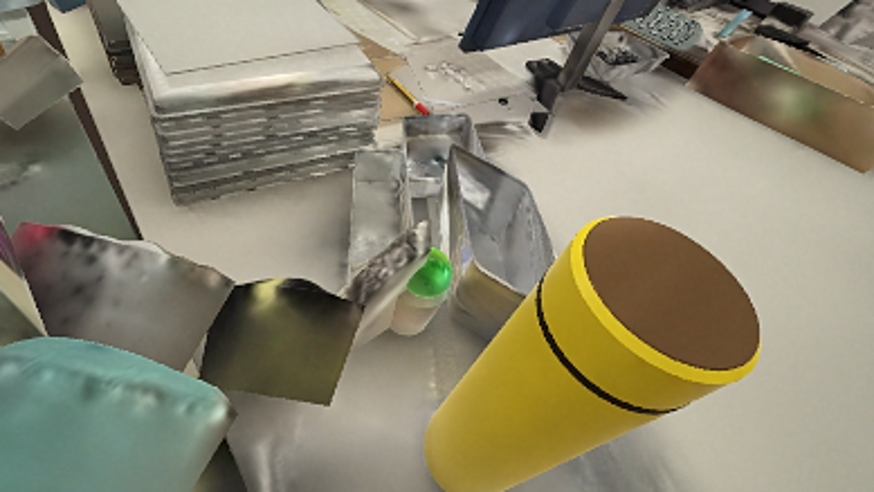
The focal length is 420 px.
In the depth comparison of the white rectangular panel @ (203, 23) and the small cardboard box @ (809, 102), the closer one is the white rectangular panel.
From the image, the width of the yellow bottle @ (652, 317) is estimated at 6.2 cm.
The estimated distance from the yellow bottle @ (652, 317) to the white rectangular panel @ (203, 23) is 44.0 cm.
